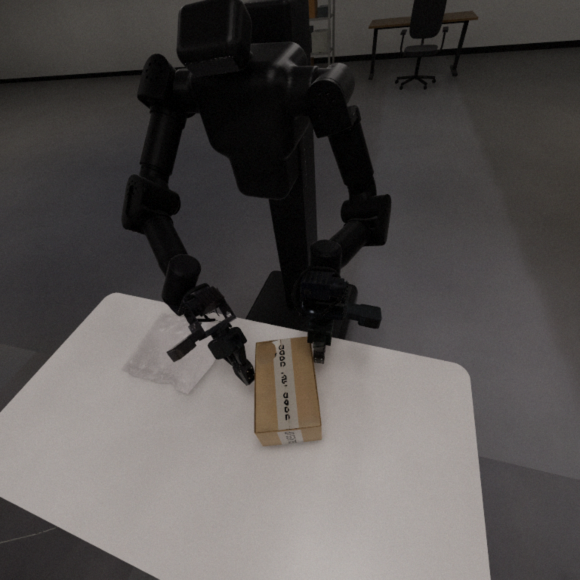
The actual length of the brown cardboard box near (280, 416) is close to 23.9 cm.
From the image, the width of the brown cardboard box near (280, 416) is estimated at 14.3 cm.
